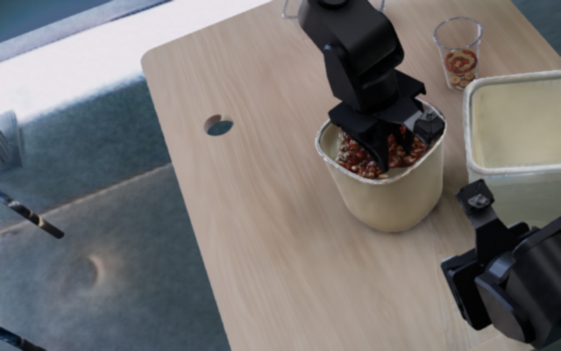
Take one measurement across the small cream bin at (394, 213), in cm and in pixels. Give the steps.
Physical size ≈ 13.2 cm
Edge pixels: (343, 198), (442, 180)
Apparent size = √((442 - 343)² + (198 - 180)²) = 101 px
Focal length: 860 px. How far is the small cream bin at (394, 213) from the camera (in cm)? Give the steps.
Depth = focal length · physical size / apparent size = 860 · 13.2 / 101 = 112.4 cm
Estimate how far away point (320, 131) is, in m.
1.112
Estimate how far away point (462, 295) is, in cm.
81.9
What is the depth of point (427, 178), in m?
1.084
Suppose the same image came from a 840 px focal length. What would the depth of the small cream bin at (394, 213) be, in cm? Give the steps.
Depth = focal length · physical size / apparent size = 840 · 13.2 / 101 = 109.8 cm
